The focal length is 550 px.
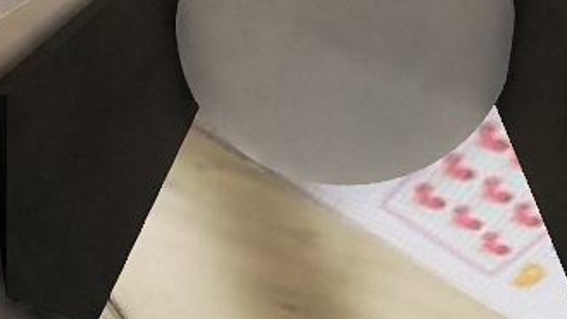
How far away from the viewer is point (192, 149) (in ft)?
0.544

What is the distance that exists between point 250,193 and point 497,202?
74 mm

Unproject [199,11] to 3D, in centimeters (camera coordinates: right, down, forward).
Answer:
(-1.2, -2.2, 8.2)

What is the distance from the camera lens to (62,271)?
0.057 metres

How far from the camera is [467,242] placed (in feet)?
0.559

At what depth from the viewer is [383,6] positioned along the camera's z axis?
0.256 feet

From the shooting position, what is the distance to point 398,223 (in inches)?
6.67

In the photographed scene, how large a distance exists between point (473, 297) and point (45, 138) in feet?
0.537

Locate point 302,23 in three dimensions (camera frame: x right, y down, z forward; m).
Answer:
(0.003, -0.020, 0.081)

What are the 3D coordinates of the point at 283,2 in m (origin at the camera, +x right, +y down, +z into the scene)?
(0.000, -0.023, 0.079)

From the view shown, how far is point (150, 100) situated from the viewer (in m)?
0.077

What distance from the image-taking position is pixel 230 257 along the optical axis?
19.0 centimetres

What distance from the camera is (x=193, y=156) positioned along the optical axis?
0.167m

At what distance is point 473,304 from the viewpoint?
18.9cm
